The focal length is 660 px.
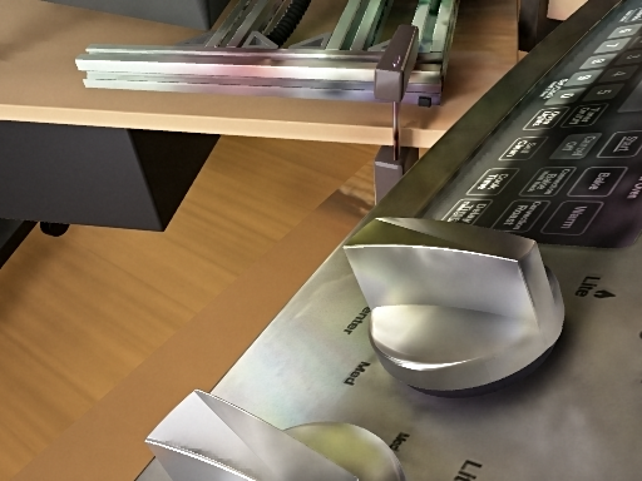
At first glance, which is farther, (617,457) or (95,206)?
(95,206)

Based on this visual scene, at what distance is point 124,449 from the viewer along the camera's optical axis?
122.5 centimetres

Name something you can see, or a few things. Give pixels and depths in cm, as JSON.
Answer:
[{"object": "range knob", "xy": [435, 310], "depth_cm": 17.3}]

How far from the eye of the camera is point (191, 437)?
0.136 m

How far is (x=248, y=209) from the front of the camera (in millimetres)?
1719

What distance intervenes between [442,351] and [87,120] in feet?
1.939

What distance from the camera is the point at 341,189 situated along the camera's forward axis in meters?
1.741

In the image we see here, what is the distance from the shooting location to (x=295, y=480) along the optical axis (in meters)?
0.116

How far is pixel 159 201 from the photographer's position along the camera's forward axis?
0.887m

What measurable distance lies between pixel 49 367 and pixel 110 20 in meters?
0.846

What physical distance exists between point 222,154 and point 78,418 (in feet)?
2.937

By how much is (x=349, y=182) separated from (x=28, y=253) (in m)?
0.845

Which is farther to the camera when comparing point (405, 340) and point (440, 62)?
point (440, 62)

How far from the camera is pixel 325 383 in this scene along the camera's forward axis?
190 mm

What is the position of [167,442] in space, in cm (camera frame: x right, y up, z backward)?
(-3.2, -4.2, -13.7)

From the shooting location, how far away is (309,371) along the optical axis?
0.651 feet

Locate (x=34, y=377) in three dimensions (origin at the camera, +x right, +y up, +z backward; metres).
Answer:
(-0.596, -0.286, -1.375)

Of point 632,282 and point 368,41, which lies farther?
point 368,41
